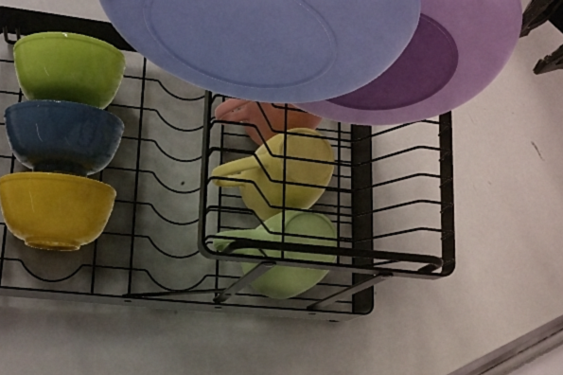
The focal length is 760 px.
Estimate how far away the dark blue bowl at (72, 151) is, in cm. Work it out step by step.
Physical size ≈ 10.7 cm
Edges: (5, 131), (119, 143)
Size in pixels = √((119 - 5)² + (143 - 131)²) = 115 px
Distance = focal length · physical size / size in pixels = 760 · 10.7 / 115 = 70.7 cm
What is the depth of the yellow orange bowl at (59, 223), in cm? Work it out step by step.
Physical size ≈ 10.0 cm
Edges: (1, 207), (109, 215)
Size in pixels = √((109 - 1)² + (215 - 207)²) = 108 px
Distance = focal length · physical size / size in pixels = 760 · 10.0 / 108 = 70.4 cm
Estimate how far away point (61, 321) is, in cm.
76.4
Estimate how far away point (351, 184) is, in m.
0.84
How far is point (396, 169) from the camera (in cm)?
88.0
